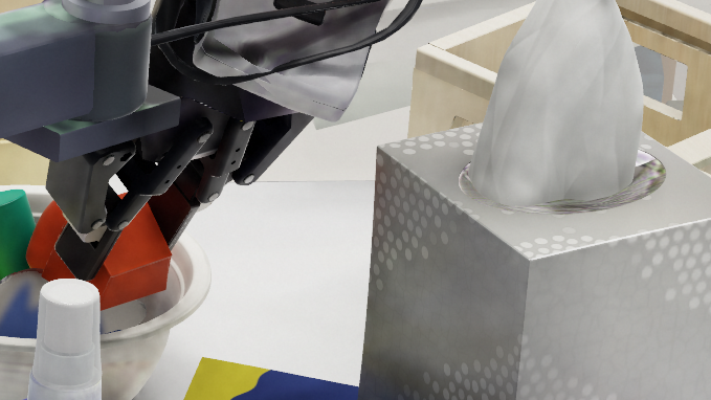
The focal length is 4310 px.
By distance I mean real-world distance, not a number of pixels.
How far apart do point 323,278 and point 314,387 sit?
19.8 cm

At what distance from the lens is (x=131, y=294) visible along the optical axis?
1.85m

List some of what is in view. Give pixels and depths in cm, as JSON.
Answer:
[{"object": "white tissue", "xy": [563, 140], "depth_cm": 172.9}, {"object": "silver tissue box", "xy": [515, 393], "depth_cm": 170.8}]

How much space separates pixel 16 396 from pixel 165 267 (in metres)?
0.09

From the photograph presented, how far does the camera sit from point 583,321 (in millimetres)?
1711

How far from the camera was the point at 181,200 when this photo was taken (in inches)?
72.75

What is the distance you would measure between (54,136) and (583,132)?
62.4 cm

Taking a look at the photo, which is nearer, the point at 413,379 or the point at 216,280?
the point at 413,379

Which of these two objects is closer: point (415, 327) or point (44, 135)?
point (44, 135)

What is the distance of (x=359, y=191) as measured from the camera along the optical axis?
2123mm

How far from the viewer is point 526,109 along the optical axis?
1.72 m

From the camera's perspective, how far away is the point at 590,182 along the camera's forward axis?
174.4cm

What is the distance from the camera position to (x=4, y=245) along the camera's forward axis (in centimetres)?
192.4

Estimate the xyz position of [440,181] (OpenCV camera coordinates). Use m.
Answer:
(0.034, -0.007, 1.737)

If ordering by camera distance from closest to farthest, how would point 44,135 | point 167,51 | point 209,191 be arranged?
point 44,135
point 167,51
point 209,191

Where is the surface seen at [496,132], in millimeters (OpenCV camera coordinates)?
(57, -27, 1729)

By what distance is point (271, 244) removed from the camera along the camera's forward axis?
6.767 ft

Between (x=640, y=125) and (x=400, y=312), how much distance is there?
0.13 m
